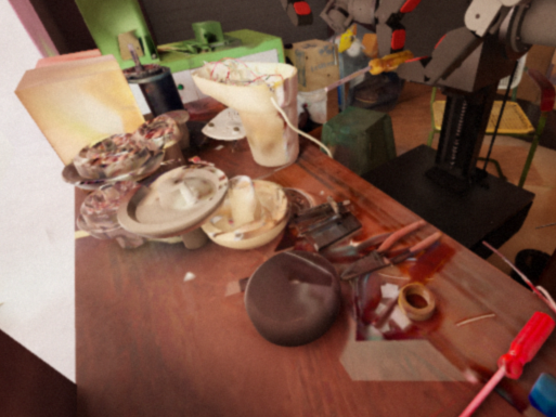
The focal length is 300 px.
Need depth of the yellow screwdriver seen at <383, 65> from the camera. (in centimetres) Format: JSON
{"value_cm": 44.9}
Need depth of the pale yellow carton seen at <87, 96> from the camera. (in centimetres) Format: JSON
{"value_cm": 70.9}
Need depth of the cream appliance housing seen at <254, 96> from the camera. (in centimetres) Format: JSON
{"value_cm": 62.9}
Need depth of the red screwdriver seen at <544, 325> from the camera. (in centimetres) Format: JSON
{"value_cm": 34.5}
